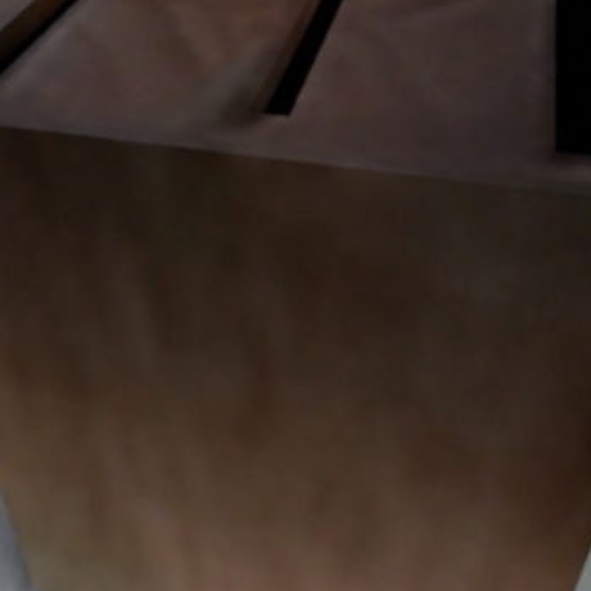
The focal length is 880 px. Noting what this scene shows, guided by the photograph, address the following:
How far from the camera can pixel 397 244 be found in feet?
0.237

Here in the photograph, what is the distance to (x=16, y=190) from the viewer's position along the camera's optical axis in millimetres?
78

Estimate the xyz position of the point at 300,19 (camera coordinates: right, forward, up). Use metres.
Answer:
(0.000, 0.091, 0.029)

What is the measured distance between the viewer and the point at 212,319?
0.083m

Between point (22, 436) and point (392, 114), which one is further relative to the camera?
point (22, 436)

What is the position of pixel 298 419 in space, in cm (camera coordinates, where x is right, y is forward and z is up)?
(0.0, 9.0, -1.2)

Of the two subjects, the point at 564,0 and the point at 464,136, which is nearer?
the point at 464,136

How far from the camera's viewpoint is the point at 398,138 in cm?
7.2

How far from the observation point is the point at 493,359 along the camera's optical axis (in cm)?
7.8

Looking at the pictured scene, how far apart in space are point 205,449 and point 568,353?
41mm

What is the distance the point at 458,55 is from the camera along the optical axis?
0.083 meters

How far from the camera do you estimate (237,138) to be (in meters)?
0.072

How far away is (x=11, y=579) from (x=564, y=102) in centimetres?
10.4

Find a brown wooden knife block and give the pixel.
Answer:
(276, 458)

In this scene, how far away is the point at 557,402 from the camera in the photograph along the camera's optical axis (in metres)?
0.080

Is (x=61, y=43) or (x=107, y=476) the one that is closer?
(x=61, y=43)

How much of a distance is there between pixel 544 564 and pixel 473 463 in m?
0.017

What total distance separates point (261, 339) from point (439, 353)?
16 millimetres
